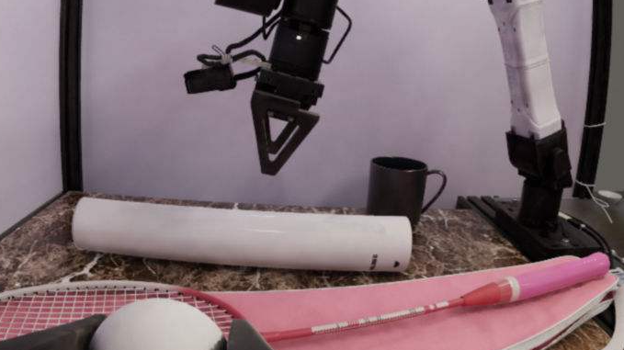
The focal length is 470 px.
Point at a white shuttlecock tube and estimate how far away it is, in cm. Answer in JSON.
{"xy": [177, 241], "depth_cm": 50.5}
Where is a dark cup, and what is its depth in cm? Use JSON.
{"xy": [398, 195], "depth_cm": 65.2}
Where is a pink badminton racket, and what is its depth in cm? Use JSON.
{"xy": [30, 292], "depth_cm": 36.2}
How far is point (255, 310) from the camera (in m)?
0.378
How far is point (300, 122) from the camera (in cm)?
44.1
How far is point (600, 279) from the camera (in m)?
0.395
